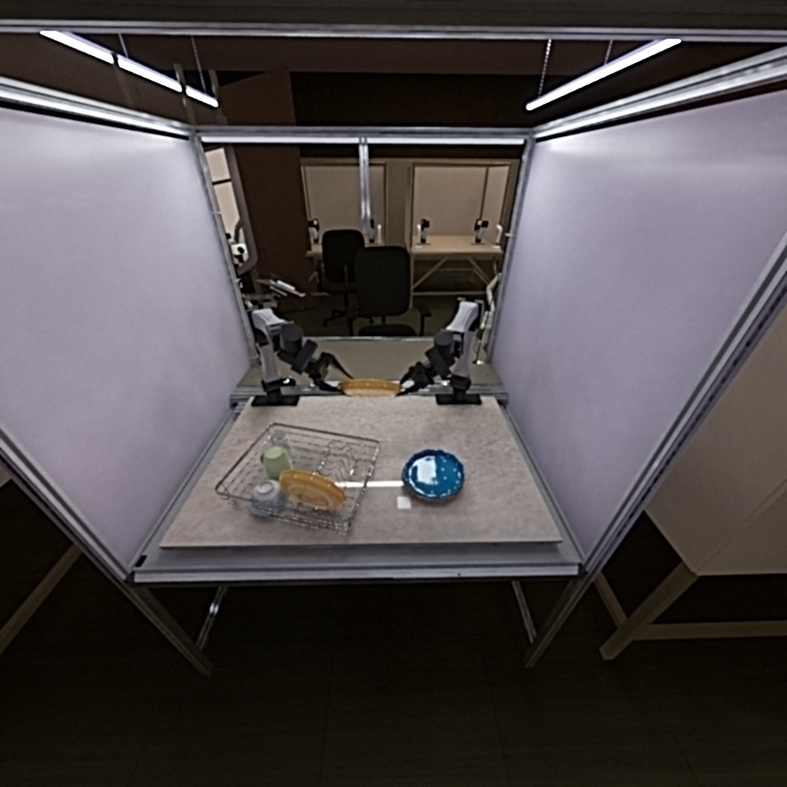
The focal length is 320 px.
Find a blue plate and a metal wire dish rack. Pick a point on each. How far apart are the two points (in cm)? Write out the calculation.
Blue plate: at (436, 470), depth ~ 105.7 cm
Metal wire dish rack: at (376, 441), depth ~ 105.3 cm
Offset across the image ~ 21.9 cm
Depth offset = 105.7 - 105.3 = 0.4 cm
Straight-line distance = sqrt(offset across the image**2 + depth offset**2) = sqrt(21.9**2 + 0.4**2) = 21.9 cm
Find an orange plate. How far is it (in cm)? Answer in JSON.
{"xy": [354, 388], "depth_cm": 89.4}
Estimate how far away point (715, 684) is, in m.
1.219
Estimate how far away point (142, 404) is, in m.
0.939
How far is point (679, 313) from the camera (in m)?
0.612
